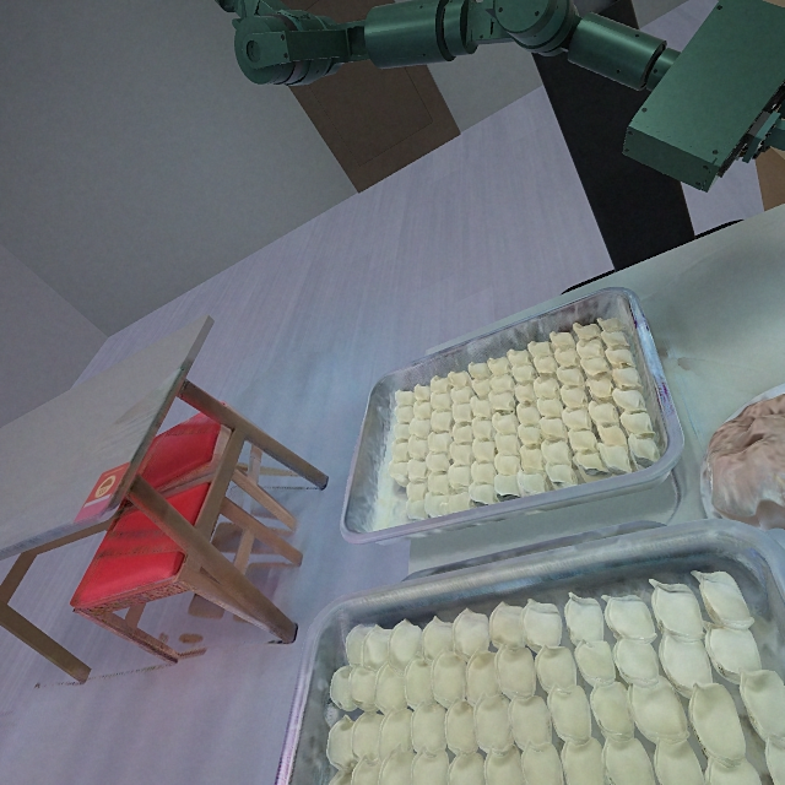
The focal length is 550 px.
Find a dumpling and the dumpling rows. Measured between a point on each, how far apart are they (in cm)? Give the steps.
Dumpling: at (355, 650), depth ≈ 50.6 cm
Dumpling rows: at (454, 416), depth ≈ 70.8 cm
Gap across the image ≈ 23.5 cm
Depth gap = 70.8 − 50.6 = 20.2 cm
Distance = √(gap across the image² + depth gap²) = √(23.5² + 20.2²) = 31.0 cm
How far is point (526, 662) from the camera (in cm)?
42.4
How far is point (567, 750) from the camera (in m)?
0.366
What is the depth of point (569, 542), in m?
0.492
